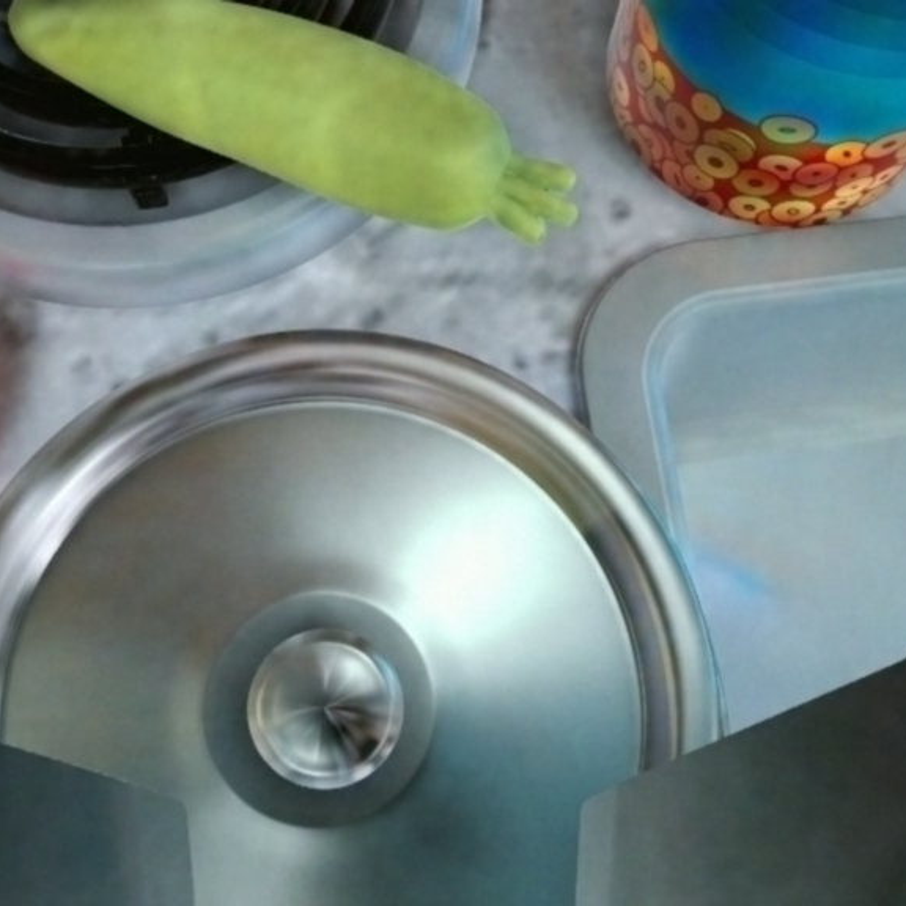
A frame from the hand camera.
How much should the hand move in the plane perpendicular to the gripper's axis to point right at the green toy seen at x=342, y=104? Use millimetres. Go 9mm left and 59mm up.
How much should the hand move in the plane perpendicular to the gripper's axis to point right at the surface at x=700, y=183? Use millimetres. Go 53mm right and 45mm up.
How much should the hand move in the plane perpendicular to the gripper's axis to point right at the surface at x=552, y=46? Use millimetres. Go 29mm right and 68mm up.
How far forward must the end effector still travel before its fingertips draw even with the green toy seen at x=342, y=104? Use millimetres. 100mm along the approach axis.
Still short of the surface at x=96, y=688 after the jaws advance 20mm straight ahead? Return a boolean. true
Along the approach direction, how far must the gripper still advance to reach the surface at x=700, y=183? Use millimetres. About 122mm along the axis.
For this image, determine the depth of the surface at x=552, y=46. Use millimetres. About 210mm from the camera.
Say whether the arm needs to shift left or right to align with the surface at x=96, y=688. Looks like left.
